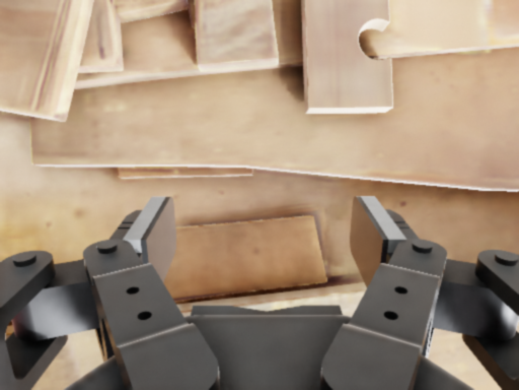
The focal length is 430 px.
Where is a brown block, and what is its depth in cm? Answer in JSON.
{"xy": [240, 266], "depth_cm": 24.3}
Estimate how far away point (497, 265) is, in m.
0.102
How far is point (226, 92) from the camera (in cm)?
23.2
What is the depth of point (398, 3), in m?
0.233
